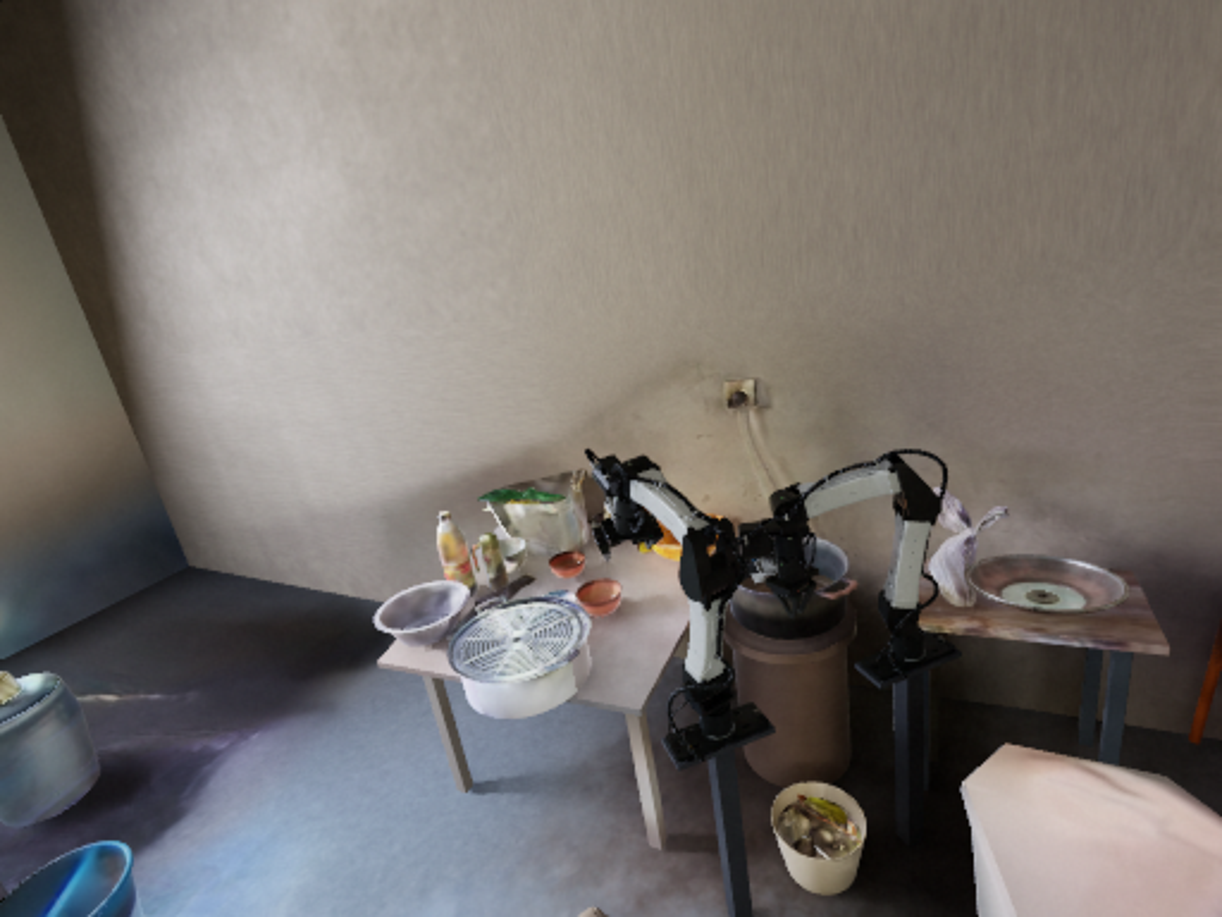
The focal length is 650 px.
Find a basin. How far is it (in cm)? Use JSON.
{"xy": [437, 602], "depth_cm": 188.8}
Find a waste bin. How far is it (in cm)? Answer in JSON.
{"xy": [819, 879], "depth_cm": 144.0}
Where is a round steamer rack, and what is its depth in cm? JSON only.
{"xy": [526, 634], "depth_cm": 152.8}
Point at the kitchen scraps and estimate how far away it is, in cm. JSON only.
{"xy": [831, 837], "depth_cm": 149.1}
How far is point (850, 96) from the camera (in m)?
1.51
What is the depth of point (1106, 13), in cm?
129.1
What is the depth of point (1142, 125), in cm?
132.7
